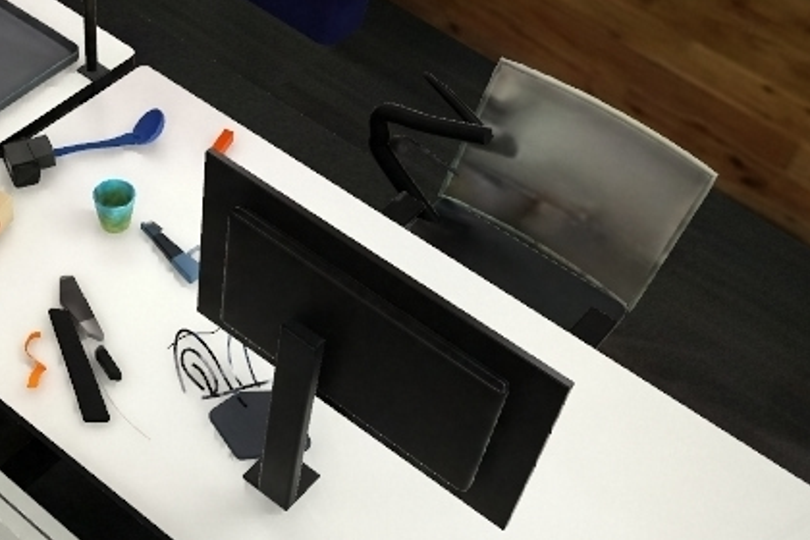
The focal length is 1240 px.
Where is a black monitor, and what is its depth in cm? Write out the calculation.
Position in the image: (284, 299)
Endpoints: (197, 295), (518, 504)
Apparent size = sqrt((518 - 197)^2 + (504 - 295)^2) = 383 px
Actual size: about 53.9 cm
Distance from the camera = focal length * actual size / apparent size = 1240 * 53.9 / 383 = 174.5 cm
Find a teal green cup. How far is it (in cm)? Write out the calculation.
Position in the image: (116, 211)
Endpoints: (114, 179), (114, 232)
Apparent size = 232 - 179 = 53 px
Actual size: about 9.5 cm
Distance from the camera = focal length * actual size / apparent size = 1240 * 9.5 / 53 = 222.3 cm
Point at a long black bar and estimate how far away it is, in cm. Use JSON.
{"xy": [91, 392], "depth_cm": 199.1}
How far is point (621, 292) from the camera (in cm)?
251.1
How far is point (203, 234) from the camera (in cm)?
167.9
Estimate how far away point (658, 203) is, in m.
2.385
